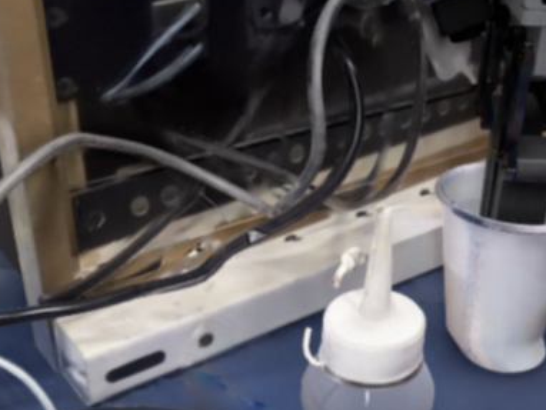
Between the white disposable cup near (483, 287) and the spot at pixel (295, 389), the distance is 103 millimeters.
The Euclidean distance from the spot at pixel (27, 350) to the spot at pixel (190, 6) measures 189 millimeters.
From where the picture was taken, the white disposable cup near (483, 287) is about 393 millimeters away.
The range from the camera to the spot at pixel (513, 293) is 390 millimeters.
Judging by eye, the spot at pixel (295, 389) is 408 millimeters from the camera.
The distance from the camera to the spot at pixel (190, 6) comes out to 406 millimeters.
